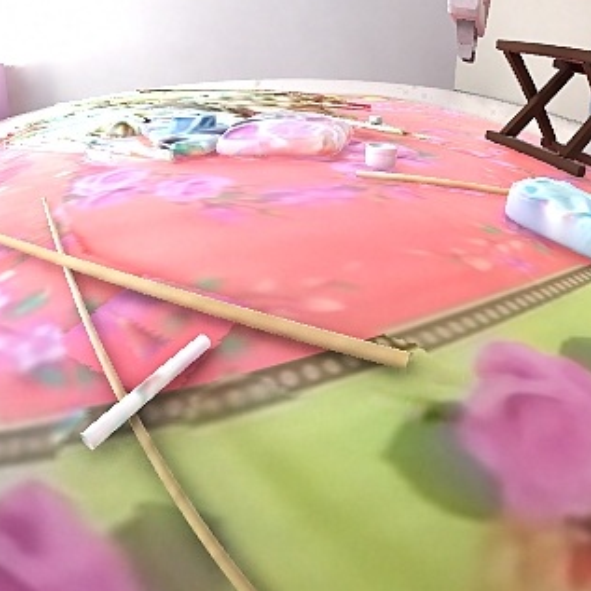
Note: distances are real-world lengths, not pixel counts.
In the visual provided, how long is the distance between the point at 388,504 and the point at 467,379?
0.075m

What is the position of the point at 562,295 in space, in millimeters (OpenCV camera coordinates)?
(185, 0, 222)

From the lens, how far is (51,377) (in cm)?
15.8

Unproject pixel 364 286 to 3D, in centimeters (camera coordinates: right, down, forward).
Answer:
(4.2, -0.6, 22.8)

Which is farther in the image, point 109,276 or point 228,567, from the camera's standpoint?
point 109,276

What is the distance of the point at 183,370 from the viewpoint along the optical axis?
0.168 metres

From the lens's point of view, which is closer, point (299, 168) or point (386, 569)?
point (386, 569)

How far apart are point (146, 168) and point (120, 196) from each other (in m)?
0.112

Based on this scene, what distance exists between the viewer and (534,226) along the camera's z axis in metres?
0.301

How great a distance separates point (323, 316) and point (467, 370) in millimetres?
80

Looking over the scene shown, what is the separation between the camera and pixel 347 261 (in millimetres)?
253

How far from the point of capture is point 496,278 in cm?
23.8

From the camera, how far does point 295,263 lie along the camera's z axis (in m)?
0.250

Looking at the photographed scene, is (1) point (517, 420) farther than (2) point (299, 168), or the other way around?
(2) point (299, 168)

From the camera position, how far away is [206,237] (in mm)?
283

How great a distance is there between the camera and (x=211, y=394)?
157 mm

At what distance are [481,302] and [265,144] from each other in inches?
14.64

